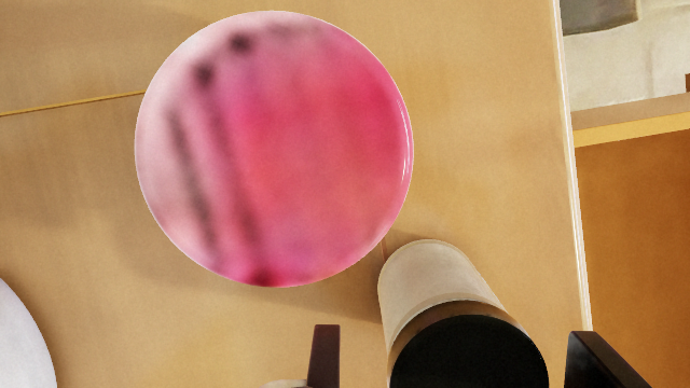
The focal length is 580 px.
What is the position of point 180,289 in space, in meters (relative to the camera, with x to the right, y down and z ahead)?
(-0.072, 0.042, 0.254)

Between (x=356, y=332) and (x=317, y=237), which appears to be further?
(x=356, y=332)

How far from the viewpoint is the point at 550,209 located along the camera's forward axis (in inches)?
9.71

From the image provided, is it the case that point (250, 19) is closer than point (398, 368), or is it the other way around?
point (250, 19)

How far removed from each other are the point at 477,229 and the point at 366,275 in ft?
0.169

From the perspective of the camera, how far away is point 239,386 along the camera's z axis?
0.858 ft

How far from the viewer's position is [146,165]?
110mm

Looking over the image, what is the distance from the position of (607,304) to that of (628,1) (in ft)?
2.556

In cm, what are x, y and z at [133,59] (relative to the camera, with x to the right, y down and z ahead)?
(-8.6, -5.5, 23.7)

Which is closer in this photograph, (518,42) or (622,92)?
(518,42)

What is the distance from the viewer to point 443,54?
0.236 metres

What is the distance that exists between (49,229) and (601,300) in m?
0.444

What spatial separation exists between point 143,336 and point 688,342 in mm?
476

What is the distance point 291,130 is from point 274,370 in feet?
0.582

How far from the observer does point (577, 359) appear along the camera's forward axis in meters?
0.154

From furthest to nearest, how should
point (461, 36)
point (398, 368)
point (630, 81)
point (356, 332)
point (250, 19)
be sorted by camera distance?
point (630, 81) → point (356, 332) → point (461, 36) → point (398, 368) → point (250, 19)

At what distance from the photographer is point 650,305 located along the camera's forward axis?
1.678 feet

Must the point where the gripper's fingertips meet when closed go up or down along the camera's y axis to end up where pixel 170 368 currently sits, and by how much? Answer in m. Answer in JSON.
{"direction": "down", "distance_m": 0.031}

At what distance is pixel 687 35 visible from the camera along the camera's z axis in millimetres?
1092

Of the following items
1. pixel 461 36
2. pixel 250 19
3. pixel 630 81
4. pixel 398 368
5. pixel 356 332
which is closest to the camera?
pixel 250 19

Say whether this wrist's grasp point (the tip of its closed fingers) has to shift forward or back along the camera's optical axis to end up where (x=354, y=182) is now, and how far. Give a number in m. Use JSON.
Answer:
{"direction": "back", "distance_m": 0.057}

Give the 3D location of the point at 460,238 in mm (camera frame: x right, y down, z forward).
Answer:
(50, 19, 249)

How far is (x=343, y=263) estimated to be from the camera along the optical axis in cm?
11.4

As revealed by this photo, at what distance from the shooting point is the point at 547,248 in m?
0.250

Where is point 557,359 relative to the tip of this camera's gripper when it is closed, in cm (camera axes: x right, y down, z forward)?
(6.4, 2.7, 9.1)

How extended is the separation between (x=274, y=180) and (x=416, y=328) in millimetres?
75

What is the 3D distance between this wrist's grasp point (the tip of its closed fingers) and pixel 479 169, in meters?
0.099
